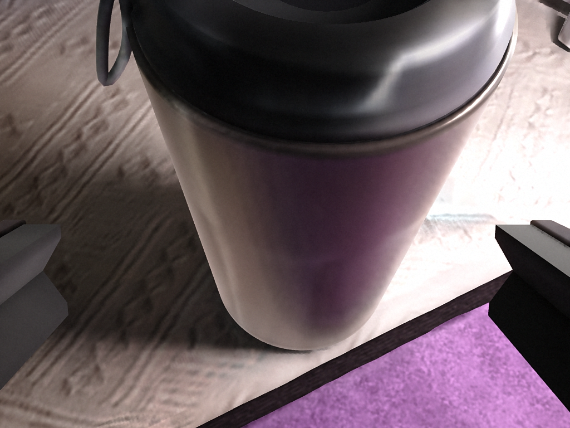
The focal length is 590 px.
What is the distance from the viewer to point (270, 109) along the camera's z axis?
4.42 inches

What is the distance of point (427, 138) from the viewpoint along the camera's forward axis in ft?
0.39

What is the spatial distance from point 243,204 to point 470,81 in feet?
0.19

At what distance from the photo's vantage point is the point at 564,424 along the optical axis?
231mm

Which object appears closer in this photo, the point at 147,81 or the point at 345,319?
the point at 147,81

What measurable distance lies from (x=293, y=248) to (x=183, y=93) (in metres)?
0.05

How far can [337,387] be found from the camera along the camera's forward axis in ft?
0.77

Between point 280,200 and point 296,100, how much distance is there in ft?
0.10

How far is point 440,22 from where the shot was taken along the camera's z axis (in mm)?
108

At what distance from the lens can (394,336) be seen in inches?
9.71

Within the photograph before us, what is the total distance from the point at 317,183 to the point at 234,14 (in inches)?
1.50

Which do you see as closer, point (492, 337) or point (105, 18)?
point (105, 18)

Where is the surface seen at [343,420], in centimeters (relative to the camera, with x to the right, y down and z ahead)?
(2.3, 8.0, 22.9)

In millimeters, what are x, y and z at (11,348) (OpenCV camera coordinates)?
(-47, 23, 102)

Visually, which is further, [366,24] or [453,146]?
[453,146]

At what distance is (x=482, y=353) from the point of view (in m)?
0.24

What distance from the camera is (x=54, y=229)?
11.9 cm
